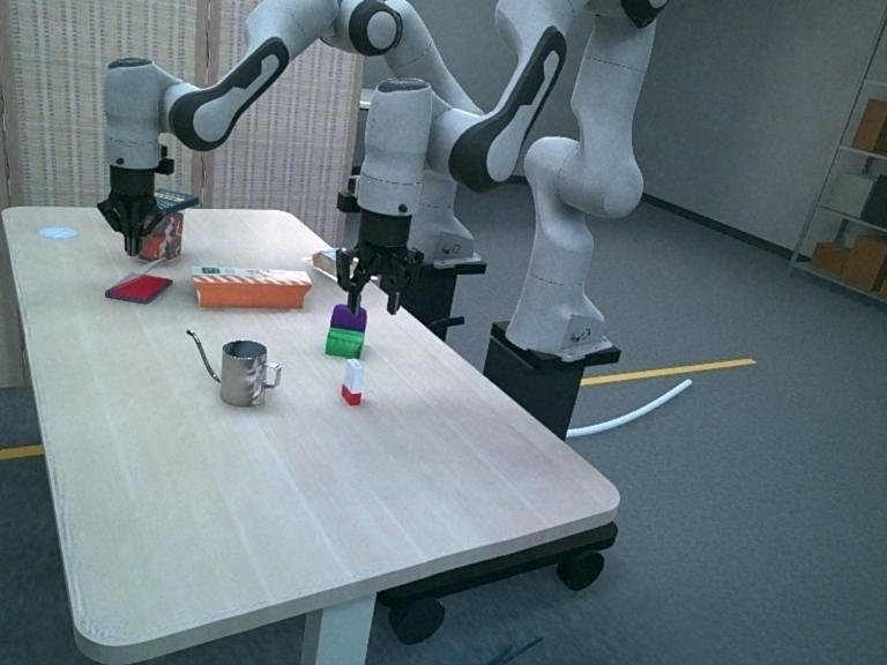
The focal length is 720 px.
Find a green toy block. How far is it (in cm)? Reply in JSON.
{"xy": [340, 337], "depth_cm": 126.8}
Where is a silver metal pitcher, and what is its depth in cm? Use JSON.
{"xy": [235, 376], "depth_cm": 104.9}
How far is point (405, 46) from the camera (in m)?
1.50
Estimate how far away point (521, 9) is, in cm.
102.6
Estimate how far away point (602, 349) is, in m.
1.44
